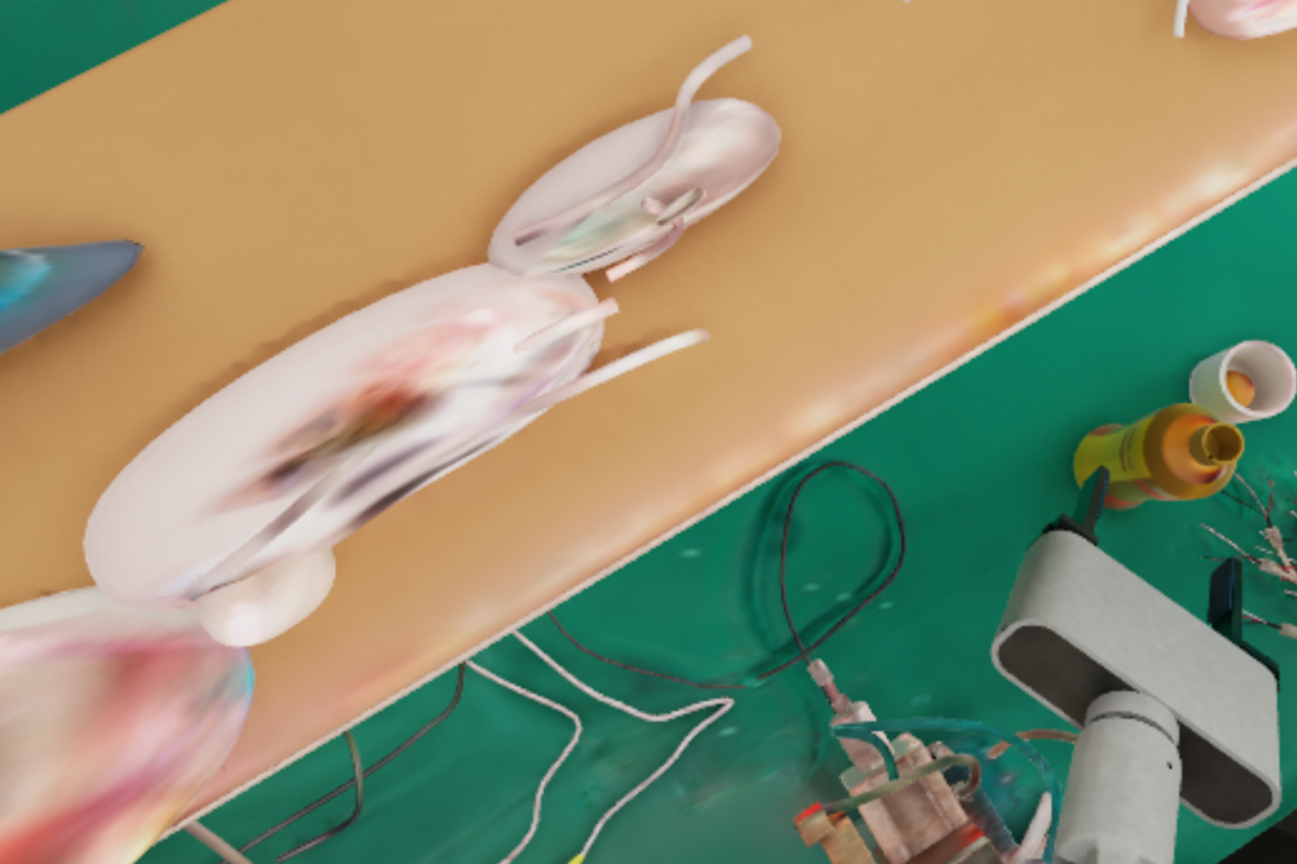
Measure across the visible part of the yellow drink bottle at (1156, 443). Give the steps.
Physical size ≈ 6.4 cm
Edges: (1152, 413), (1165, 500)
Size in pixels = √((1165 - 1152)² + (500 - 413)²) = 88 px
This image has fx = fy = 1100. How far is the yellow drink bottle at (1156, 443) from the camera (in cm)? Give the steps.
Depth = focal length · physical size / size in pixels = 1100 · 6.4 / 88 = 80.0 cm
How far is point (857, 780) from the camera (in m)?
0.802
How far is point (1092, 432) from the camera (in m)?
0.922
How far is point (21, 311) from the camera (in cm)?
43.2
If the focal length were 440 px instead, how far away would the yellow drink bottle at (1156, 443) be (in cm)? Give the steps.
Depth = focal length · physical size / size in pixels = 440 · 6.4 / 88 = 32.0 cm
